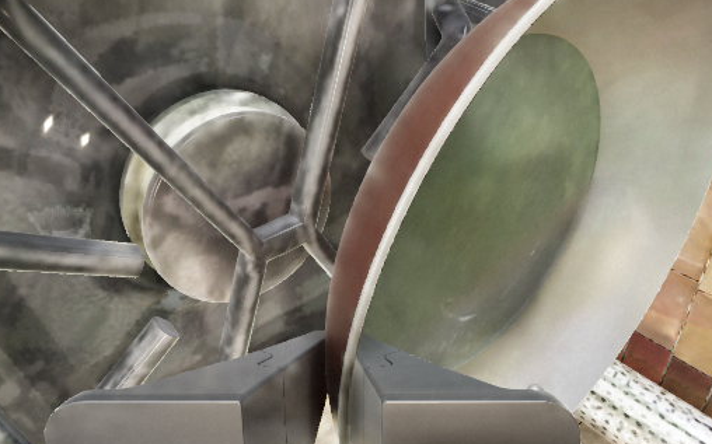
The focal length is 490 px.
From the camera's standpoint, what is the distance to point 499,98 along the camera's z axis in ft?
0.528

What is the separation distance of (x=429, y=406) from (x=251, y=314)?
0.133 meters

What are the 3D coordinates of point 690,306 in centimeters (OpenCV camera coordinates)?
(36.2, 9.1, 52.6)

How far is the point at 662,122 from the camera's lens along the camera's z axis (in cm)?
20.7

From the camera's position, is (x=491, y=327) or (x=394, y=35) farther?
(x=394, y=35)

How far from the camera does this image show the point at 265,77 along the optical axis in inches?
8.65

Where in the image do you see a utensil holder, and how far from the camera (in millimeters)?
(618, 405), 527 millimeters

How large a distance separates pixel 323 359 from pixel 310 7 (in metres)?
0.169

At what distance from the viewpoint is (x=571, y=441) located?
0.070 m

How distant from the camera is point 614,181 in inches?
8.95

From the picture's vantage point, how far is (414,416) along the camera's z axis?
7.0 centimetres

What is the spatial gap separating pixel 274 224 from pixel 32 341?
120 millimetres

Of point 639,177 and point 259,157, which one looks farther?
point 639,177

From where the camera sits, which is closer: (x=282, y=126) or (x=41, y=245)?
(x=41, y=245)

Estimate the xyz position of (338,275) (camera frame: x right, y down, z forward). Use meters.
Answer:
(-0.004, 0.012, 0.115)

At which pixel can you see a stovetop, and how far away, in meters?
[317, 160], 0.182 meters

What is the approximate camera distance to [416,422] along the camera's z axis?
70 millimetres

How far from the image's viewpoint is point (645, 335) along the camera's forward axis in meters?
0.584

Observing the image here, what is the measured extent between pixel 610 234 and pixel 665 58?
3.41 inches
